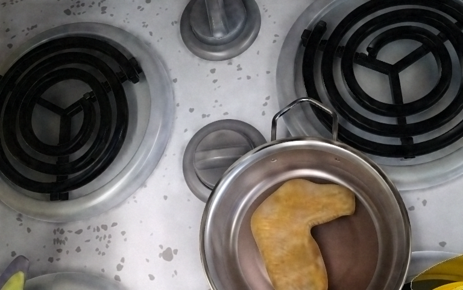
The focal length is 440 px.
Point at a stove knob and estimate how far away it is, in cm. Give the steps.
Position in the image: (231, 19)
Opposite edges: (190, 22), (245, 22)
Apparent size = 245 - 190 = 55 px
Real size ~ 3.5 cm
Depth = focal length * real size / apparent size = 440 * 3.5 / 55 = 28.0 cm
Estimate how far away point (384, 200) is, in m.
0.216
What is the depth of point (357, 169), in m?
0.225
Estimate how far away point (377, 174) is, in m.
0.213
